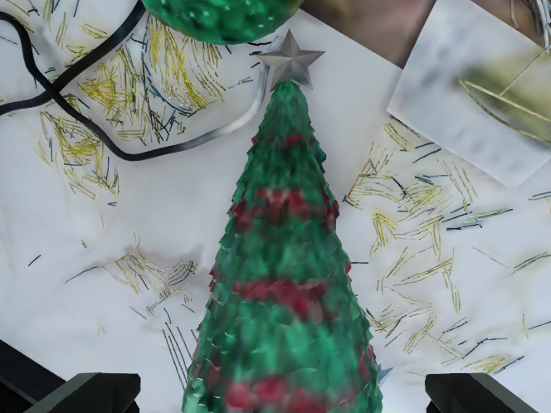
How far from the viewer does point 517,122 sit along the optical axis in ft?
0.37

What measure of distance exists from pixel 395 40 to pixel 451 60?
0.03 metres

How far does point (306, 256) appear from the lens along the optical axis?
0.338ft

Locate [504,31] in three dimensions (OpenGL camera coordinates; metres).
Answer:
(0.105, 0.080, -0.104)

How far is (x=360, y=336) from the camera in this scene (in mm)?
106

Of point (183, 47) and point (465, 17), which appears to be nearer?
point (465, 17)

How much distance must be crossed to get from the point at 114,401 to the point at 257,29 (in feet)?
0.49

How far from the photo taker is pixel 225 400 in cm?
9.8

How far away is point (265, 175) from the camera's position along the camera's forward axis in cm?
11.3

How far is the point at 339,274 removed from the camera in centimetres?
11.2

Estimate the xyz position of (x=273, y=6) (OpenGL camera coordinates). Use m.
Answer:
(-0.001, 0.094, -0.112)

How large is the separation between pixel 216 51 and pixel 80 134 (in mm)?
113

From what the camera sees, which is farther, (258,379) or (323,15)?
(323,15)

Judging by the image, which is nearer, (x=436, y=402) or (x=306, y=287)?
(x=436, y=402)

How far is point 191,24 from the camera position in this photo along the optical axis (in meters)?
0.12

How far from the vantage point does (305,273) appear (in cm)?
10.1

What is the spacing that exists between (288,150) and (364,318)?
0.291 feet

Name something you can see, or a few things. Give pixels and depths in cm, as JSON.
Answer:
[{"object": "cord", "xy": [1, 110], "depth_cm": 17.8}]
